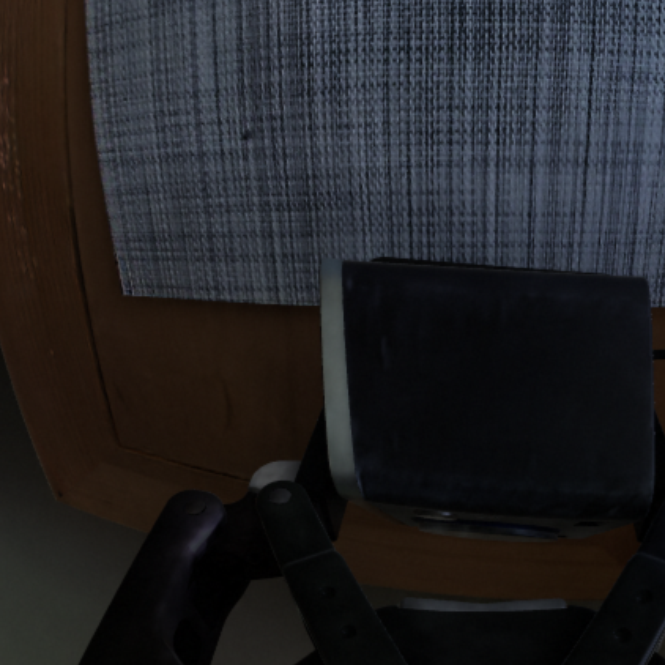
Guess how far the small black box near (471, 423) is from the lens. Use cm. roughly 12.0cm
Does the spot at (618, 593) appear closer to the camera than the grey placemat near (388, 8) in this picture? yes
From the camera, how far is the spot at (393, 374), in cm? roughly 12.8cm
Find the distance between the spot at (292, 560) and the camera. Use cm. roughly 10.8cm
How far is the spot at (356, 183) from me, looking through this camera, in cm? roughly 21.3cm
